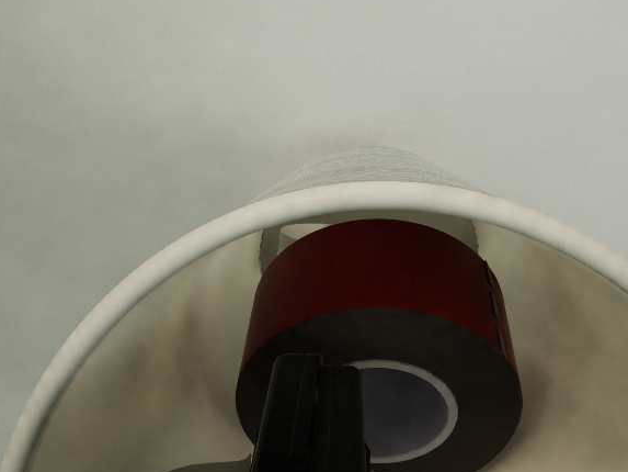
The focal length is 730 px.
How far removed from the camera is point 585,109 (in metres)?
0.197

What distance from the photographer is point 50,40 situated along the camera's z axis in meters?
0.201

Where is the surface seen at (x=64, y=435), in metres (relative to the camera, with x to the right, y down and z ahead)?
(-0.029, 0.023, 0.087)

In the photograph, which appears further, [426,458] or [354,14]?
[354,14]

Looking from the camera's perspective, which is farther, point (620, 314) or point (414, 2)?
point (414, 2)

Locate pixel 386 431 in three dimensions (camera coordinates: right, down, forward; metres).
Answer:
(0.015, 0.039, 0.147)

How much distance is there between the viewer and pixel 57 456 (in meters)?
0.088

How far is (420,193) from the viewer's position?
68 mm

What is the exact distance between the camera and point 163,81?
0.662ft

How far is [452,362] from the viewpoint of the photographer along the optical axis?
0.125 meters

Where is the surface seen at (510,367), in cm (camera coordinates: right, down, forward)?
(3.4, 2.3, 12.5)

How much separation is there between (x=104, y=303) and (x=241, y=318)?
0.109 metres

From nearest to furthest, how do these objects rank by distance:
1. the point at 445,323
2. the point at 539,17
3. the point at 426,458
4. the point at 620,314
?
1. the point at 620,314
2. the point at 445,323
3. the point at 426,458
4. the point at 539,17

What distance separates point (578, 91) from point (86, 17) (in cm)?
13.4

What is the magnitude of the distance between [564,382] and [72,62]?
5.93 inches

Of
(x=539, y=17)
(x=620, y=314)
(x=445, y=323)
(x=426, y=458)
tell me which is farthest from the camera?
(x=539, y=17)

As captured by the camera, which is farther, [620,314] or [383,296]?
[383,296]

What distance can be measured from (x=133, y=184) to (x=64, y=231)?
25 millimetres

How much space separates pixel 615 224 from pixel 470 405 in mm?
98

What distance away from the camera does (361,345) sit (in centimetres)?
12.4

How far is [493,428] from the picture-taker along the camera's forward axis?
0.135 m

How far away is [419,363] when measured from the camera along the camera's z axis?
0.126 metres

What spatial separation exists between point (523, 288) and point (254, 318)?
0.061m
